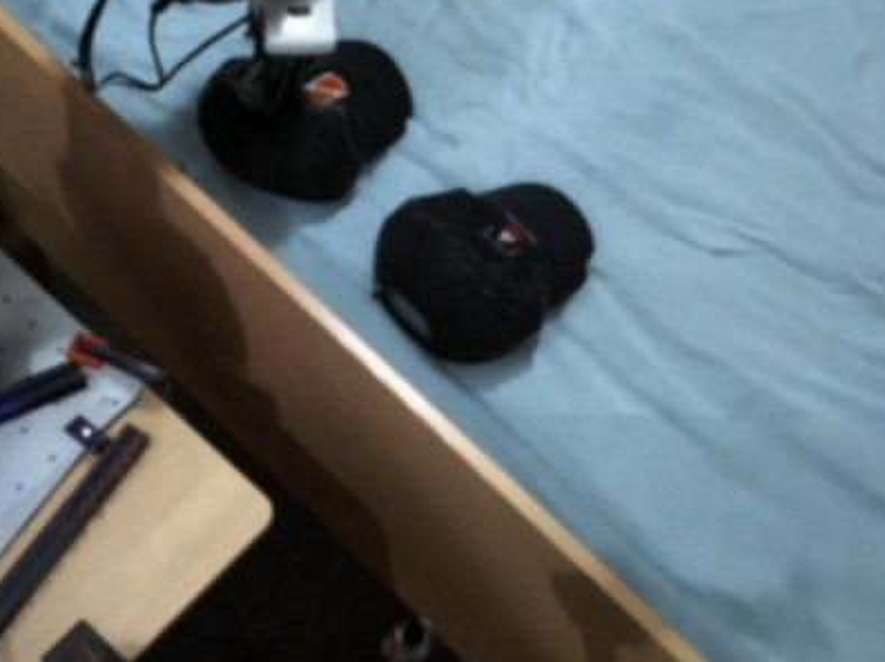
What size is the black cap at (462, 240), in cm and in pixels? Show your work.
Physical size ≈ 19.6 cm
Edge pixels: (418, 196), (543, 321)
Size in pixels = √((543 − 418)² + (321 − 196)²) = 177 px
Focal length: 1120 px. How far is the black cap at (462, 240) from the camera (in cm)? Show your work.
Depth = focal length × physical size ÷ size in pixels = 1120 × 19.6 ÷ 177 = 124.0 cm
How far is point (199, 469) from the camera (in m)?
1.116
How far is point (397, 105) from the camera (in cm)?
133.4
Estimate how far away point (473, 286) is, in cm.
113.9
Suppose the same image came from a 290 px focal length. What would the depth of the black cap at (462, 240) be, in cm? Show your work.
Depth = focal length × physical size ÷ size in pixels = 290 × 19.6 ÷ 177 = 32.1 cm
